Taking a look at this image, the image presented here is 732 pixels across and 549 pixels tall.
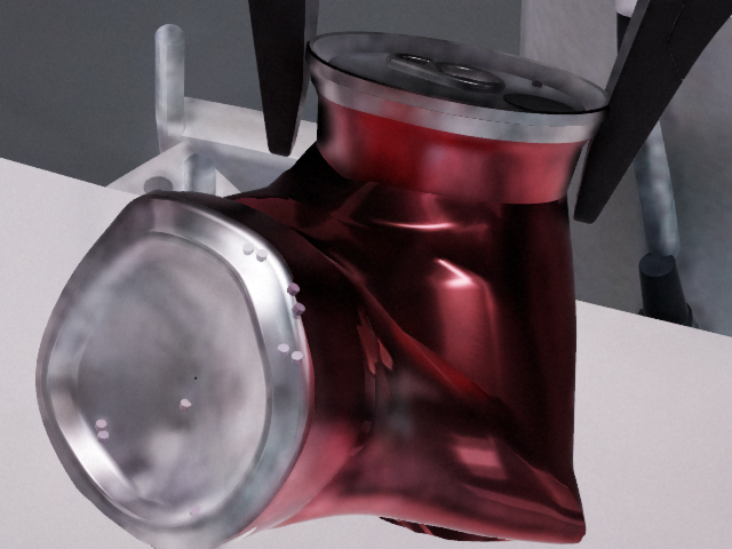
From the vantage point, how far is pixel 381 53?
64.0 cm

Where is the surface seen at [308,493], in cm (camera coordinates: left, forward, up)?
(0.9, 56.0, -3.5)

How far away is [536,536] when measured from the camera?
57.7cm

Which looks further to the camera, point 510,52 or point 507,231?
point 510,52

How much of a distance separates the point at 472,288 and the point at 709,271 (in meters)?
0.634

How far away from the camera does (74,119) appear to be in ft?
6.536

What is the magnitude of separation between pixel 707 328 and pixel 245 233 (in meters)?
0.701

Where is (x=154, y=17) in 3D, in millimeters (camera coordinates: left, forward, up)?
(125, 2042, 152)

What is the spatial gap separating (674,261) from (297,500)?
1.938 ft

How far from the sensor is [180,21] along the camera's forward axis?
204.1 cm

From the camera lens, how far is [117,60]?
202.1 centimetres

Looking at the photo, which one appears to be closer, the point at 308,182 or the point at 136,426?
the point at 136,426

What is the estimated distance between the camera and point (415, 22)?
2.044 metres

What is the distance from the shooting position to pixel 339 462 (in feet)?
1.835

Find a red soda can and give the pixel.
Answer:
[305,381]

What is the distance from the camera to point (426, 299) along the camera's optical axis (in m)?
0.595

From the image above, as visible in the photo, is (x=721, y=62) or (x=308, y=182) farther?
(x=721, y=62)

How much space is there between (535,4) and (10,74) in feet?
2.792
